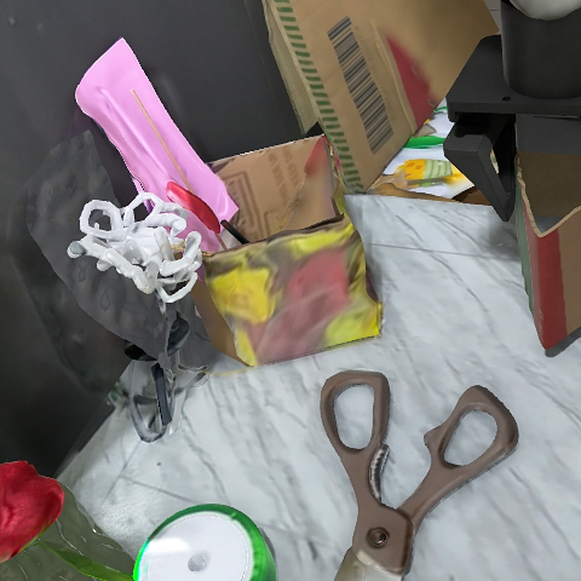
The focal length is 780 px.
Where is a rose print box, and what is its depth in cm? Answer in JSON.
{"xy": [288, 279], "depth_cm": 49.6}
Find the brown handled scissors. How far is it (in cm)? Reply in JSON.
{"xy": [392, 540], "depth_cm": 41.3}
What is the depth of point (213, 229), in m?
0.49
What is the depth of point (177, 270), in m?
0.43
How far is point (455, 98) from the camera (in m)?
0.40
